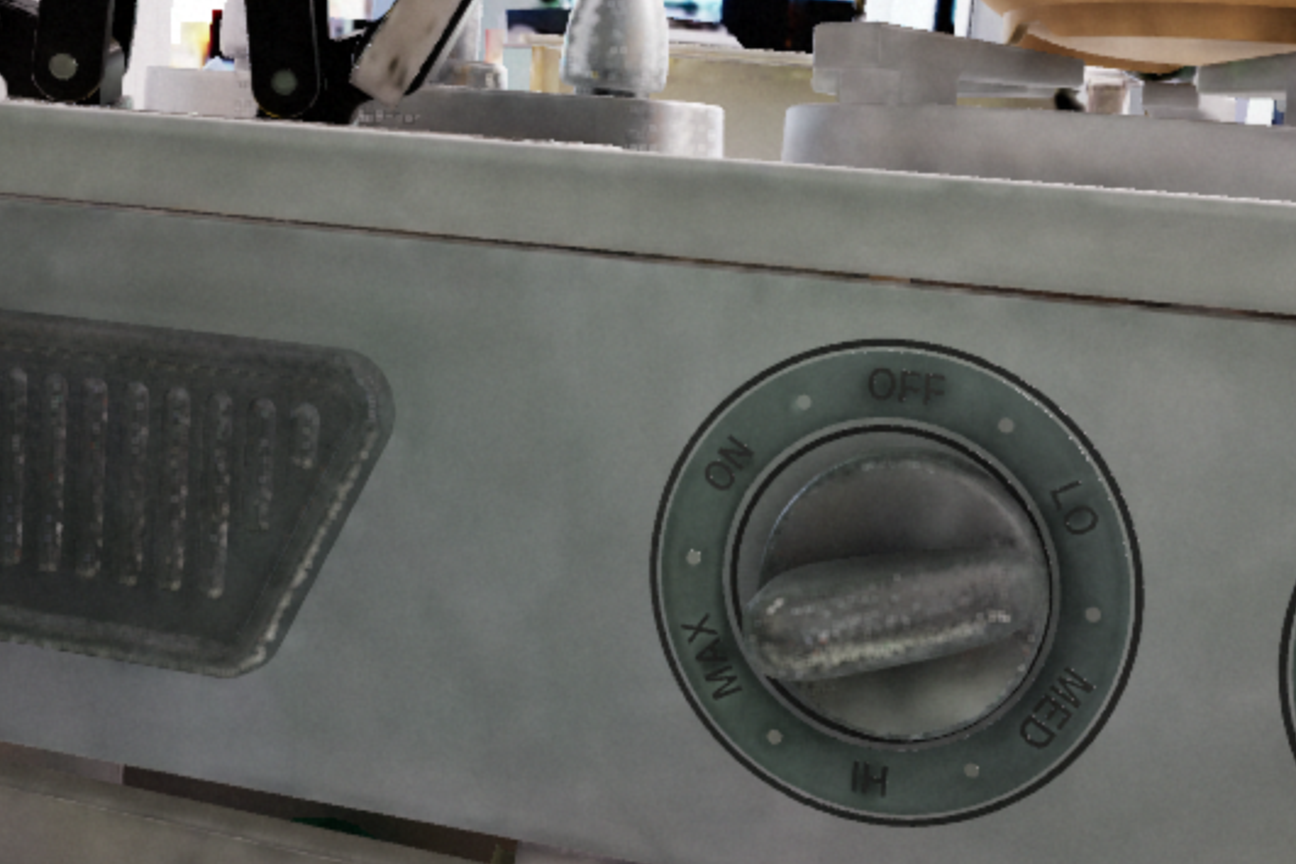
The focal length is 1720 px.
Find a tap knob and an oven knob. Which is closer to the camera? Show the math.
Tap knob: pixel (623, 28), depth ≈ 43.2 cm
Oven knob: pixel (887, 616), depth ≈ 18.5 cm
Depths: 18.5 < 43.2
Answer: oven knob
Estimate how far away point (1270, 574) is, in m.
0.194
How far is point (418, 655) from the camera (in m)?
0.223
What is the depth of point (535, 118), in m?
0.423
